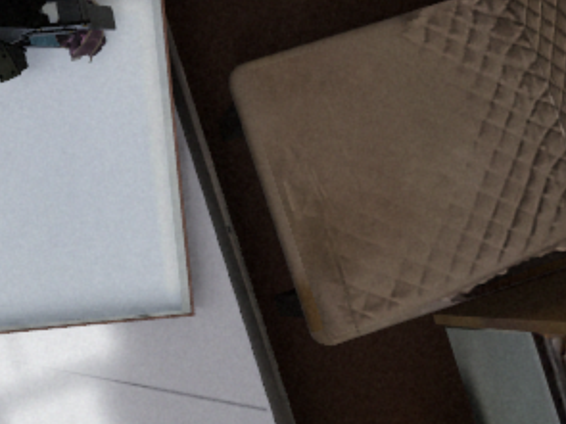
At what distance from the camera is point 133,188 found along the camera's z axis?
3.931 ft

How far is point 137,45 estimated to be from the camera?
120.9 cm

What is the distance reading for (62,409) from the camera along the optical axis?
3.848 ft

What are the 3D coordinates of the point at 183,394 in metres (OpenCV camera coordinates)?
(-0.103, 0.189, 1.195)

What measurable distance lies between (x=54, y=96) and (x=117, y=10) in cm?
11.4

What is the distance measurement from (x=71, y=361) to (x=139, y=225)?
15.6 centimetres

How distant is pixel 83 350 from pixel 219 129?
0.840 metres

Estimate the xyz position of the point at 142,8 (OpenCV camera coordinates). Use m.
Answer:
(-0.148, -0.215, 1.213)

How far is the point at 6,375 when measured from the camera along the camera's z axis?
45.89 inches

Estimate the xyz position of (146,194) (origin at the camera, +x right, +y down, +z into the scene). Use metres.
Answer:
(-0.142, -0.018, 1.200)

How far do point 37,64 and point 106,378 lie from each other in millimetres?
334

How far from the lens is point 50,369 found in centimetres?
117.4

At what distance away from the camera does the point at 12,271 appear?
1171 mm

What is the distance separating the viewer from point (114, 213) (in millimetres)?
1193

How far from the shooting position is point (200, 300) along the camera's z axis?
47.45 inches

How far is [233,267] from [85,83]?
9.73 inches

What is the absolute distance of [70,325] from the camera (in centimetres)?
106.2
